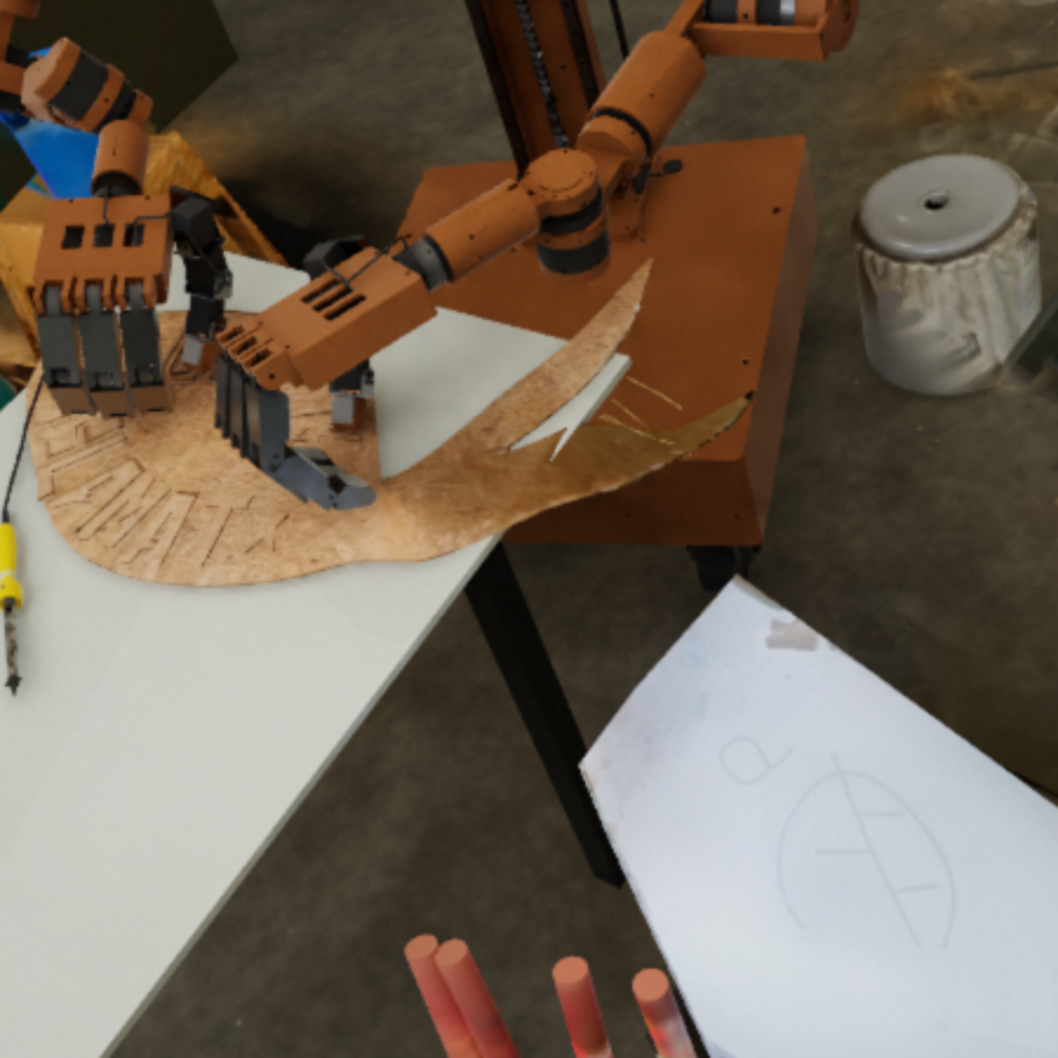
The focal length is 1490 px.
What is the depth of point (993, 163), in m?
2.033
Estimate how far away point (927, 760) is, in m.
1.098
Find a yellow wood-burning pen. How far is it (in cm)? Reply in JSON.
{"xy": [8, 598], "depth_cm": 132.8}
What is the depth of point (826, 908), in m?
1.046
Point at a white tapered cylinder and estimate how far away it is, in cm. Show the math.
Pixel: (936, 262)
Edges: (941, 155), (952, 394)
Apparent span = sqrt((952 - 941)^2 + (394 - 155)^2) = 239 px
Real span ≈ 33.0 cm
Distance = focal length * real span / apparent span = 1490 * 33.0 / 239 = 205.7 cm
